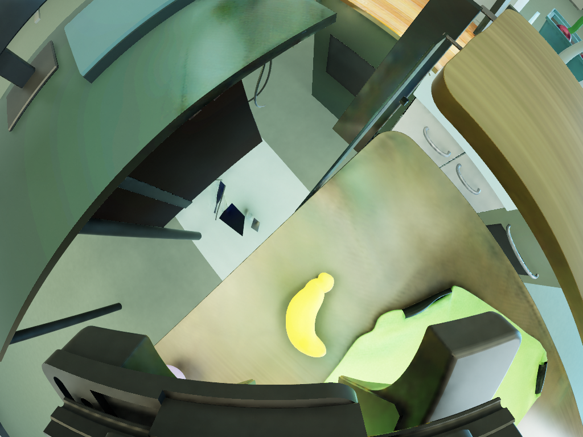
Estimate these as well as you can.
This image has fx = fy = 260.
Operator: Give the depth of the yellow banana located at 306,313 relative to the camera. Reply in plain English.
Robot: 182 millimetres, roughly.
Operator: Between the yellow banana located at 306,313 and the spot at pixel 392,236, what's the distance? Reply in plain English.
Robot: Roughly 93 millimetres in a straight line.
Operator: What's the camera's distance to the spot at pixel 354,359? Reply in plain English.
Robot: Close to 194 millimetres.
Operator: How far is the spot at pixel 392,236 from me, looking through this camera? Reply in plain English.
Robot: It's roughly 206 millimetres from the lens.
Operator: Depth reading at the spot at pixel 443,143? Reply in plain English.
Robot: It's roughly 551 millimetres from the lens.
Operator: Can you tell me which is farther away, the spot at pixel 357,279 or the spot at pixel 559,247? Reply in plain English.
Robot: It would be the spot at pixel 357,279.
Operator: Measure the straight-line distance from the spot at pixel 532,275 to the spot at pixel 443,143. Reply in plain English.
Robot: Around 444 millimetres, point to point.
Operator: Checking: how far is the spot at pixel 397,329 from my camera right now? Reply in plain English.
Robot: About 194 millimetres.
